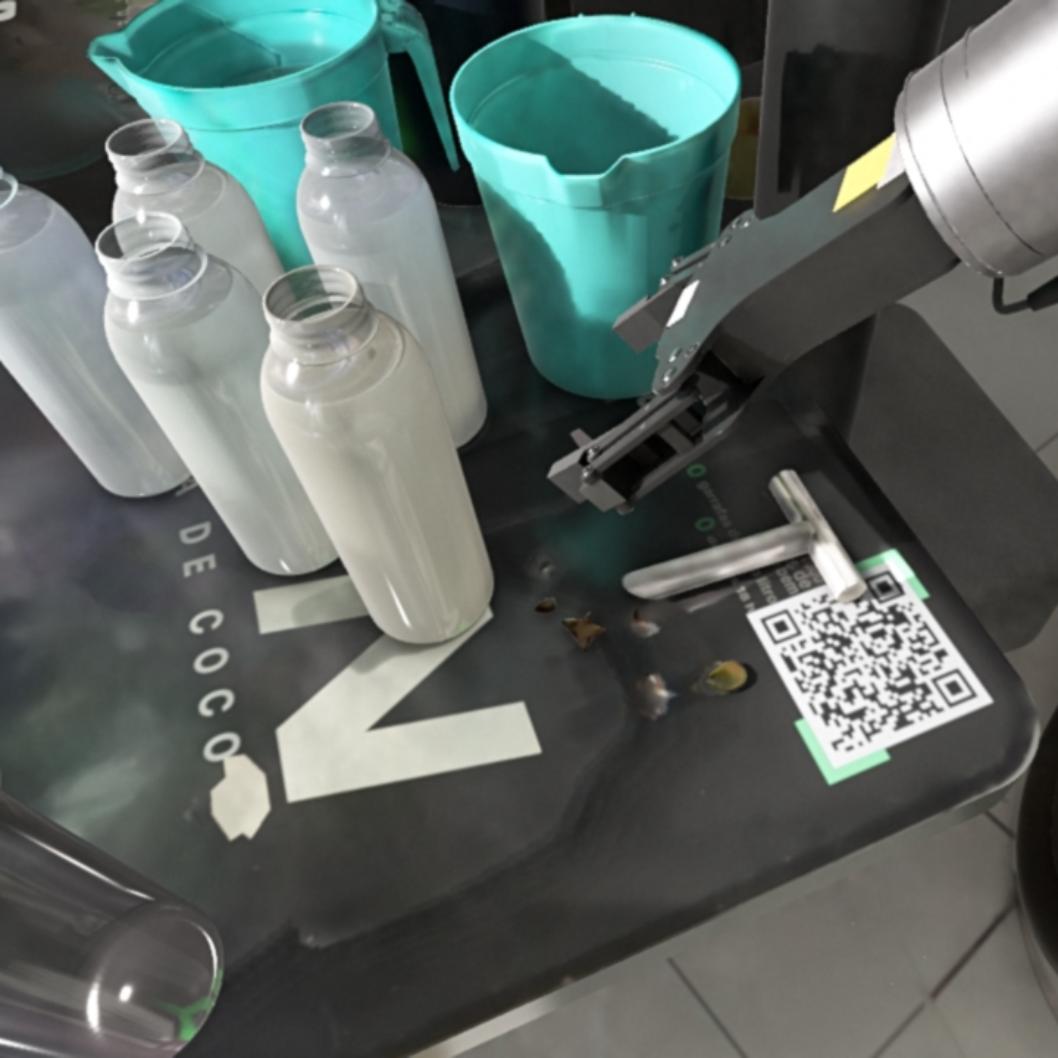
Q: Planning a pinch grasp: is the filled clear bottle at (346,437) narrower than the 40 millimeters finger gap? Return a boolean.
A: False
Q: How far is the filled clear bottle at (346,437) from where the picture was taken? Tell me briefly.
A: Close to 345 millimeters.
